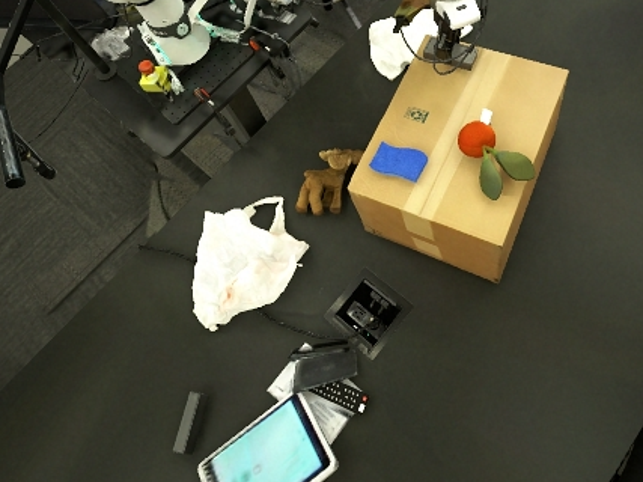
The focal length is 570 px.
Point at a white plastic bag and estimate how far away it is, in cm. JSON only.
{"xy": [255, 280], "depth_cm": 134.5}
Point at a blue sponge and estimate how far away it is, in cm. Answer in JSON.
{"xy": [386, 158], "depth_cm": 126.5}
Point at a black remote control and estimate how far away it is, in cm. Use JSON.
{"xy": [356, 396], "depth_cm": 128.4}
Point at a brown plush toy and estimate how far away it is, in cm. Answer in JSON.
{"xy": [310, 186], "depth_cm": 150.8}
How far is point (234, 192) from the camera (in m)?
1.61
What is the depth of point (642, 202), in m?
1.41
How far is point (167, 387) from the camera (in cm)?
137.8
